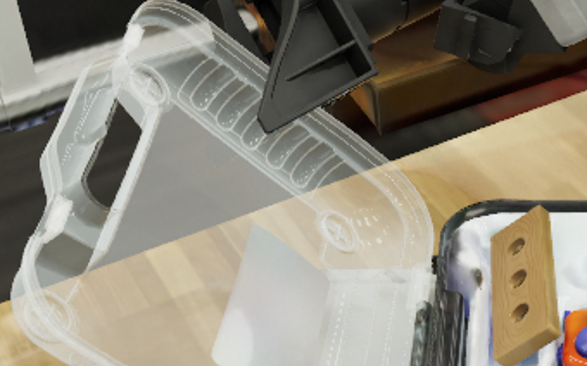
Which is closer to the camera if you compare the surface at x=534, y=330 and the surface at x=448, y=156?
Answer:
The surface at x=534, y=330.
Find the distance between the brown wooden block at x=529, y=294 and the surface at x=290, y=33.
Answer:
208 mm.
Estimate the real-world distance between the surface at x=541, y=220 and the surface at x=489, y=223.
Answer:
48 mm.
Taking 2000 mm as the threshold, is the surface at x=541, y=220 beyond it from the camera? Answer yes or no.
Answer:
No.
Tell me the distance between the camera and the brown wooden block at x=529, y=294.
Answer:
867 mm.
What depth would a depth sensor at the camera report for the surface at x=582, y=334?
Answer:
823 mm.
